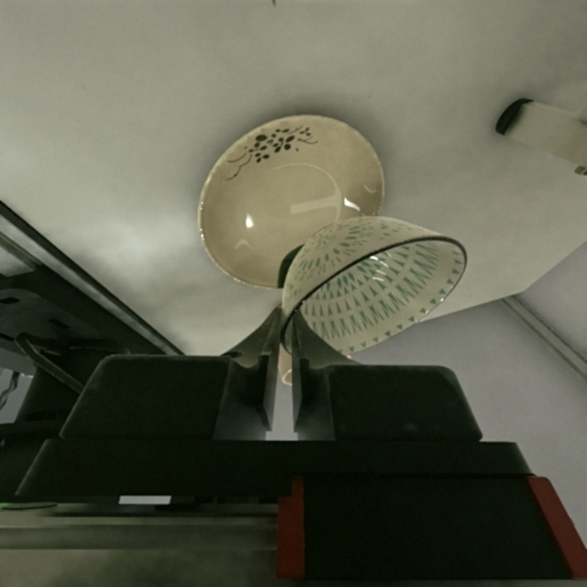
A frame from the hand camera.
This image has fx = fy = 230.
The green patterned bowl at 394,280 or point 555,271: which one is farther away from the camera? point 555,271
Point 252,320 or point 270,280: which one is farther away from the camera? point 252,320
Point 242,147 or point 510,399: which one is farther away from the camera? point 510,399
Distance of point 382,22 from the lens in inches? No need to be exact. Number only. 5
